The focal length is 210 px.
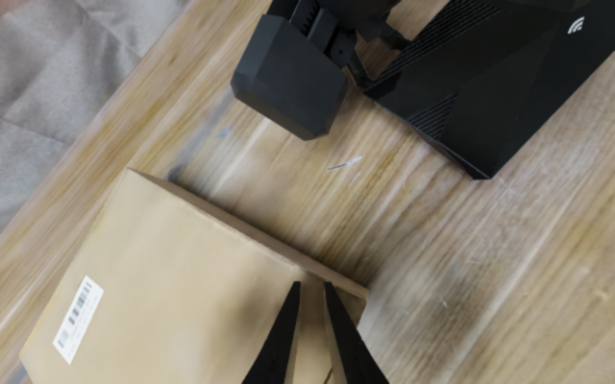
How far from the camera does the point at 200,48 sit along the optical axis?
352mm

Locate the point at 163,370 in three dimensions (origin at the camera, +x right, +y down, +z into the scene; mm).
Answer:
(-108, 134, 156)

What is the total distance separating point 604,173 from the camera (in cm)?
15.7

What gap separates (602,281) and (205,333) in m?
0.283

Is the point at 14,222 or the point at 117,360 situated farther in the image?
the point at 14,222

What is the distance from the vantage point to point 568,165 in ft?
0.541

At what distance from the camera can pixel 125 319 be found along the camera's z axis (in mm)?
178

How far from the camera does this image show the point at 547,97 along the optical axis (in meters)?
0.159

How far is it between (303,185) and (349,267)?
0.313 ft

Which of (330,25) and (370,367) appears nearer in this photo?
(370,367)

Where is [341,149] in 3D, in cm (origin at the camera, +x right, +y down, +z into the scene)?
(3.7, -4.7, 22.6)

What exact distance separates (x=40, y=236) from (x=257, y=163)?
40.7 cm

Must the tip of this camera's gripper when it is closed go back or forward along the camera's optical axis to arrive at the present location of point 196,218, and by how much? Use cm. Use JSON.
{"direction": "forward", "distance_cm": 6.4}

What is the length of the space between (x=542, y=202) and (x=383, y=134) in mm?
136

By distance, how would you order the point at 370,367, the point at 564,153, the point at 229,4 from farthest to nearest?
the point at 229,4, the point at 564,153, the point at 370,367

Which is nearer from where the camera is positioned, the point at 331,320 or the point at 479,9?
the point at 331,320

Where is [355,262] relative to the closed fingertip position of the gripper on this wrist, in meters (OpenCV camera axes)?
(0.041, 0.010, 0.072)

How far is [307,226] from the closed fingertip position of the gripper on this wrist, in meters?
0.097

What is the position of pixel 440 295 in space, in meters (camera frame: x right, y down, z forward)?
(0.107, 0.083, 0.167)

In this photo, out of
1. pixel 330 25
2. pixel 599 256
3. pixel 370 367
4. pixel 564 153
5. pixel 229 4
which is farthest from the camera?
pixel 229 4

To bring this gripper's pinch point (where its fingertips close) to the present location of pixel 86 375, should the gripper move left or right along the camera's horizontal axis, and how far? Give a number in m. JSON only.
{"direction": "left", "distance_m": 0.191}

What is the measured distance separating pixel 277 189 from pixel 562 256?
24.3 cm

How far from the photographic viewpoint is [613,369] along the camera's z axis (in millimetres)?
131

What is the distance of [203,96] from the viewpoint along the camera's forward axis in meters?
0.317

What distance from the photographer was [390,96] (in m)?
0.188

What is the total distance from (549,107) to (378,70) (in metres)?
0.151

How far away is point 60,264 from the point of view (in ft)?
1.022
